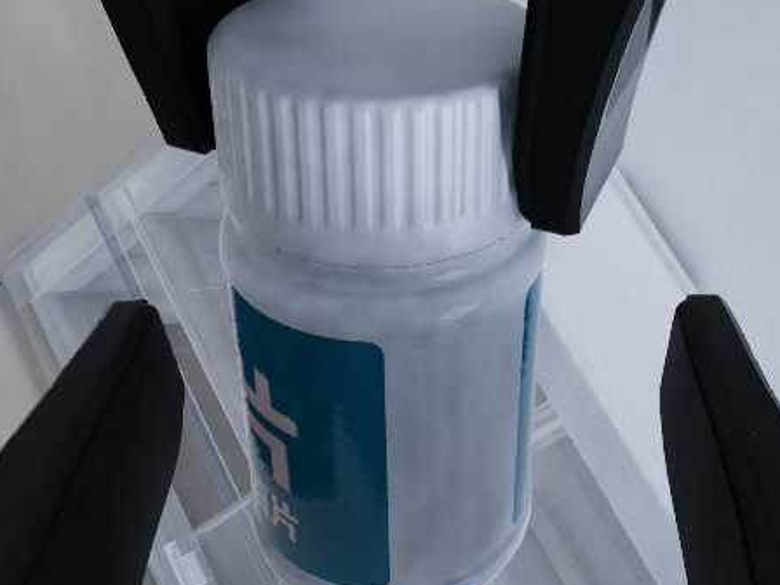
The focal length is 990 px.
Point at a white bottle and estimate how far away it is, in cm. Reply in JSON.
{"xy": [357, 436], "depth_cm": 10.6}
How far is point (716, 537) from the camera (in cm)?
10.9
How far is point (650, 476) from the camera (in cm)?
34.9
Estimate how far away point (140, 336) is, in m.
0.122
